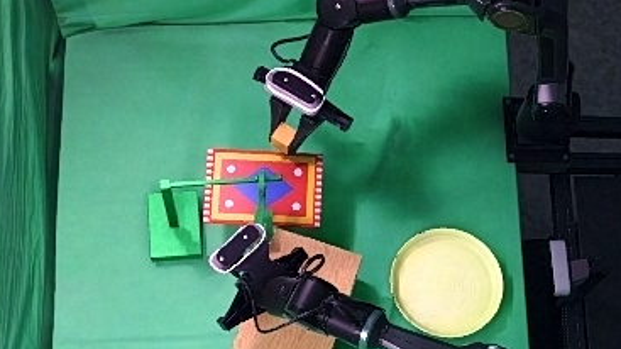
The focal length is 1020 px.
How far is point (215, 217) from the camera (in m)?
1.574
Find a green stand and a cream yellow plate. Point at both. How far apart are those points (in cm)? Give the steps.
Green stand: at (173, 243), depth ≈ 161.6 cm
Cream yellow plate: at (469, 282), depth ≈ 167.2 cm
Difference across the image ≈ 47.8 cm
Depth difference = 167.2 - 161.6 = 5.6 cm
Total distance = √(difference across the image² + depth difference²) = √(47.8² + 5.6²) = 48.1 cm
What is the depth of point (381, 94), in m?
1.757
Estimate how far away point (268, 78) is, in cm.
145.1
